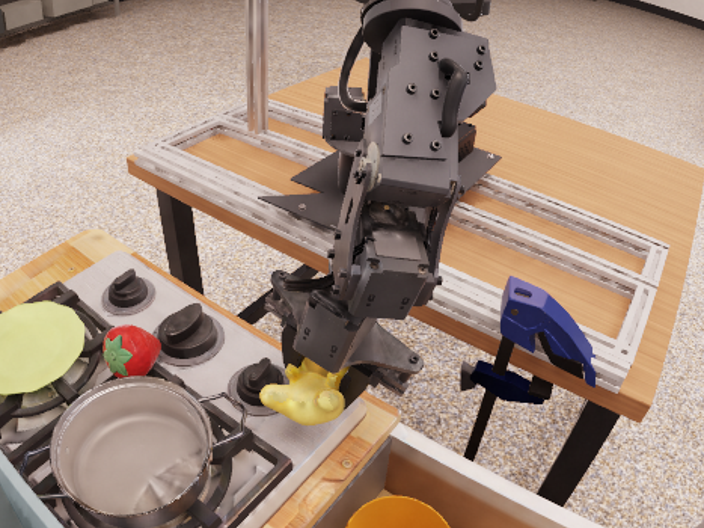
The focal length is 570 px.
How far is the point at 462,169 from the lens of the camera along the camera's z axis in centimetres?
62.2

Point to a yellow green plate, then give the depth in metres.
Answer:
(52, 338), 0.387 metres

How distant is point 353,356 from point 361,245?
0.08 m

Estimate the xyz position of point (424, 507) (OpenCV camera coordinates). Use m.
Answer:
(0.049, 0.172, 0.374)

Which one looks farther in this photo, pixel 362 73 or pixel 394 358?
pixel 362 73

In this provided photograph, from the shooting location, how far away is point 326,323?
27.2cm

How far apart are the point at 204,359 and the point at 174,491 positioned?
12.4 centimetres

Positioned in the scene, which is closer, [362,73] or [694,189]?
[694,189]

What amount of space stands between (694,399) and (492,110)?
30.81 inches

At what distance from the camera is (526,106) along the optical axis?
904 millimetres

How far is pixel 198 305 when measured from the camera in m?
0.43

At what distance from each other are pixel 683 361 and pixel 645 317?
34.73 inches

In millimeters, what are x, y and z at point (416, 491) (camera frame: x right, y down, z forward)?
(49, 178, 420)

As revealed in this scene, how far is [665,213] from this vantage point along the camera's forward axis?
2.134 feet

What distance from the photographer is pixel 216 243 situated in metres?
1.44

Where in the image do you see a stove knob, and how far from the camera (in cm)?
(196,340), 41.5 cm

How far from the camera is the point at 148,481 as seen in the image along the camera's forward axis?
30.8 cm

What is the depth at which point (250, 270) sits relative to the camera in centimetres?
136.2

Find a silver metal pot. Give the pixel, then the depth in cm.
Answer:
(142,483), 30.7 cm

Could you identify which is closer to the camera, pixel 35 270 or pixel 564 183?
pixel 35 270
